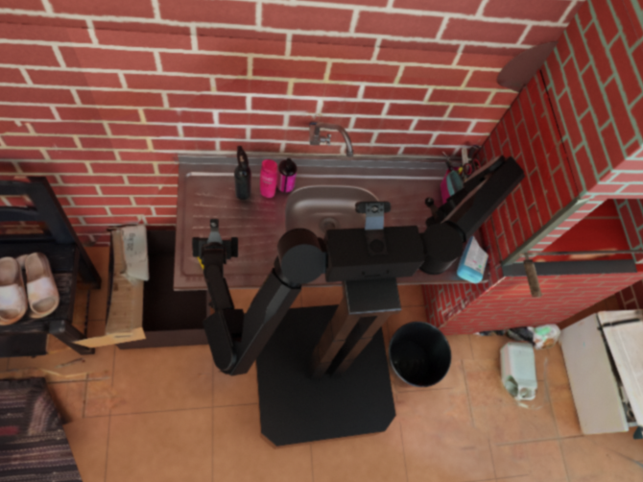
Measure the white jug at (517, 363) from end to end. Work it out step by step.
Actual size ~ 30.4 cm
Opposite edges: (515, 341), (521, 401)
Apparent size = sqrt((521 - 515)**2 + (401 - 341)**2) = 60 px
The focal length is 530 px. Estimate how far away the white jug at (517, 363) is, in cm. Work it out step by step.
Depth = focal length * actual size / apparent size = 530 * 30.4 / 60 = 268.5 cm
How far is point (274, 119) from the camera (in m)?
1.904
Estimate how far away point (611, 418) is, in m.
2.563
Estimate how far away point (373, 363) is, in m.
2.496
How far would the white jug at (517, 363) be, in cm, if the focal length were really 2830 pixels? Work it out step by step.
Depth = focal length * actual size / apparent size = 2830 * 30.4 / 60 = 1433.9 cm
